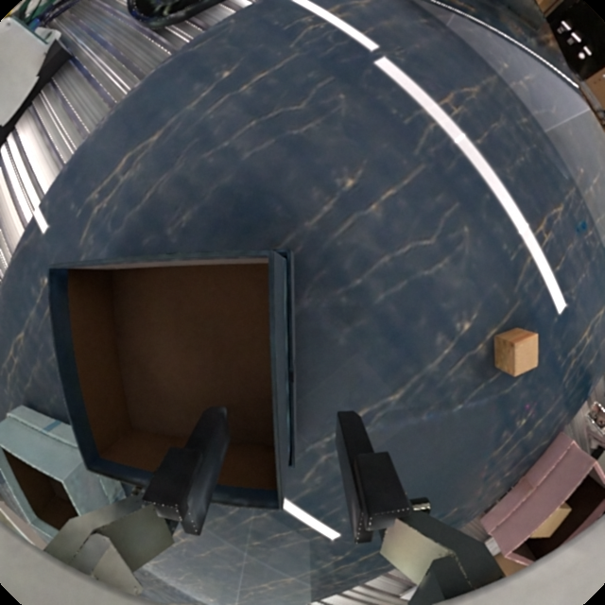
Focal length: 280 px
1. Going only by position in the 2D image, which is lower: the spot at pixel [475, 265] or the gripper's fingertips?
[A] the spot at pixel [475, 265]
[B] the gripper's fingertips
[B]
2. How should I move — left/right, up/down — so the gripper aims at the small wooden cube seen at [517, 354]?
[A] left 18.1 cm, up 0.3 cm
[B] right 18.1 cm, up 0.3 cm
[B]
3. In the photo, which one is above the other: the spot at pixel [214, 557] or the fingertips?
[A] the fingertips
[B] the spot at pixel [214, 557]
[A]
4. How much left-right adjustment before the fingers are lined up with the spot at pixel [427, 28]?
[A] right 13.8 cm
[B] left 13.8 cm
[A]
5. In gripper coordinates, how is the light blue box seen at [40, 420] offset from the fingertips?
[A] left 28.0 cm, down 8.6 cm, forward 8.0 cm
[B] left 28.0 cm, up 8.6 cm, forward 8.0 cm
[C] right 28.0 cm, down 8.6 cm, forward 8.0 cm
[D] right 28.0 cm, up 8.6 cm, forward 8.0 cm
[A]
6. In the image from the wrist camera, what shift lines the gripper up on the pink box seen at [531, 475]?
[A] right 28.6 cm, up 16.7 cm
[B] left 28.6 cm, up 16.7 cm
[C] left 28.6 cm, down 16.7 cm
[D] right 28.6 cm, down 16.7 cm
[D]
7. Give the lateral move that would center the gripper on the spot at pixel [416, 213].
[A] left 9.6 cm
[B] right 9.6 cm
[B]
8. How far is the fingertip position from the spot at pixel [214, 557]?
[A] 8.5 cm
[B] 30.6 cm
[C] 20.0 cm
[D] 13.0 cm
[B]
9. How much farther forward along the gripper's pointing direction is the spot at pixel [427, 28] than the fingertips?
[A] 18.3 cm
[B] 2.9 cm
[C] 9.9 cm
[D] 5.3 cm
[C]
